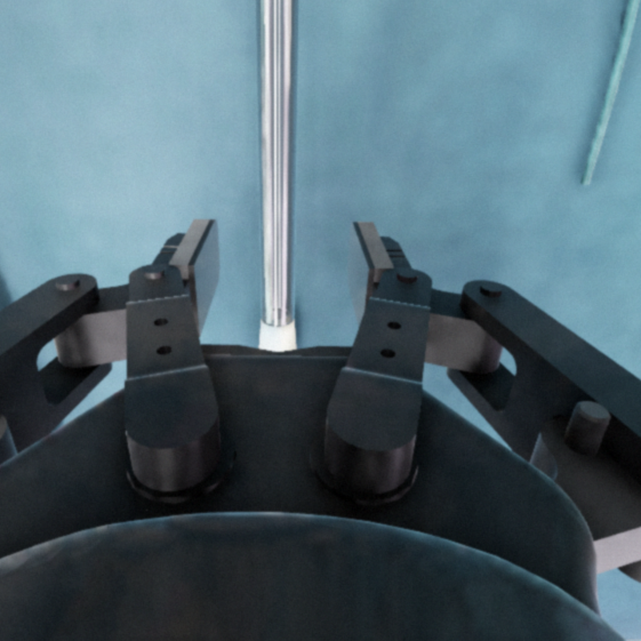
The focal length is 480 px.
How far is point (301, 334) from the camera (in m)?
0.234
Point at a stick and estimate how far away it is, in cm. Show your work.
Pixel: (279, 235)
Edge pixels: (257, 118), (297, 118)
Apparent span = 297 - 257 = 40 px
Physical span: about 1.5 cm
Depth = focal length * physical span / apparent span = 480 * 1.5 / 40 = 18.0 cm
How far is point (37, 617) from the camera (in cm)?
2.7
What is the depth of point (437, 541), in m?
0.033
